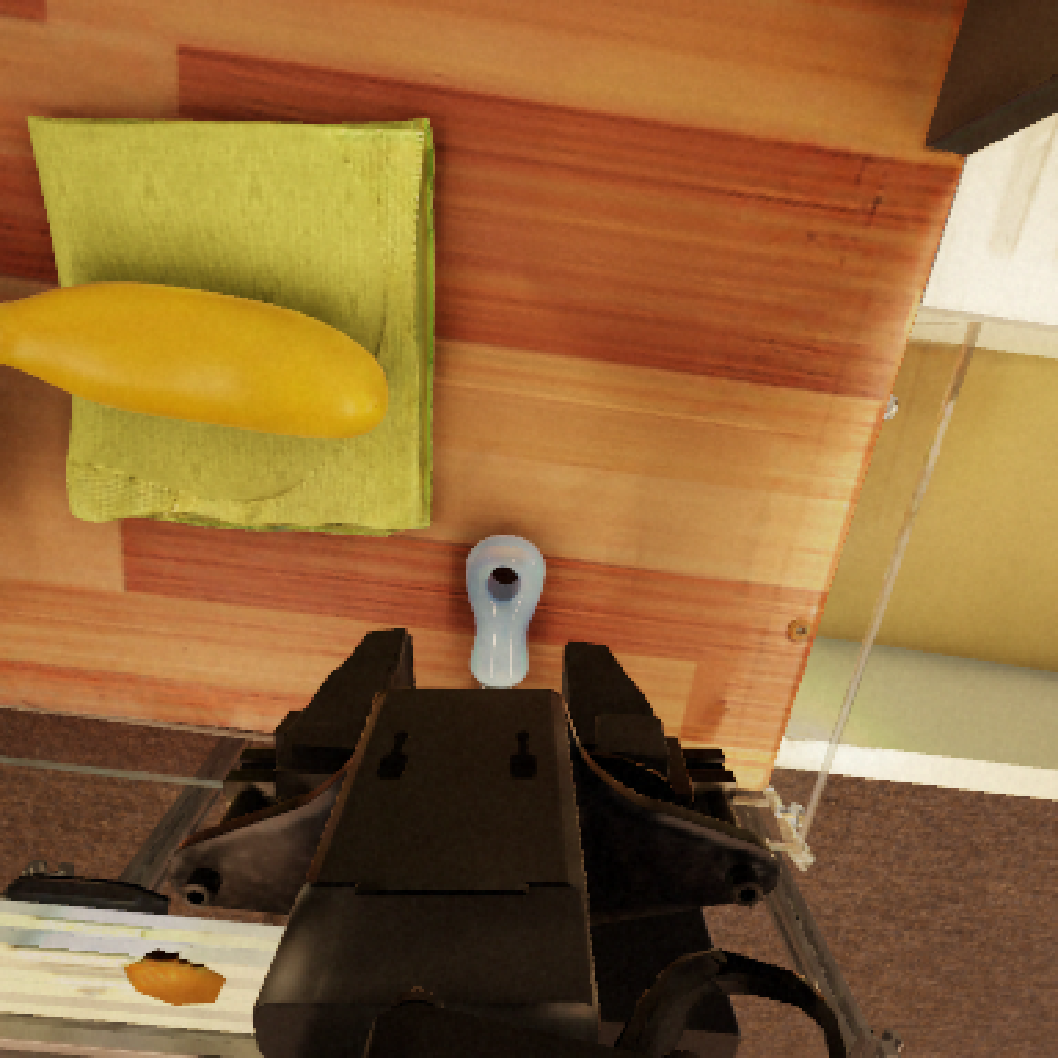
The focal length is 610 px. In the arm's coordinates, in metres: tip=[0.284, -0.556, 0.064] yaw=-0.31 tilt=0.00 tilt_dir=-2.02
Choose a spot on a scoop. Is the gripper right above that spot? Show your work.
Scoop: at (505, 613)
Spot straight below the gripper: (492, 648)
Offset right in the picture ≈ 0.004 m
Offset up in the picture ≈ 0.012 m
Picture right, in the arm's axes = (cos(yaw), sin(yaw)) = (cos(-0.31), sin(-0.31)) = (0.952, -0.305)
Picture up, in the arm's axes = (-sin(yaw), cos(yaw)) = (0.305, 0.952)
Move = offset right × picture right + offset up × picture up = 0.004 × (0.952, -0.305) + 0.012 × (0.305, 0.952) = (0.007, 0.010) m
Goal = tip + move = (0.284, -0.556) + (0.007, 0.010) = (0.291, -0.546) m
Length of the move = √(0.007² + 0.010²) = 0.012 m
Lined up (within 0.02 m)? 0.012 < 0.02, so yes
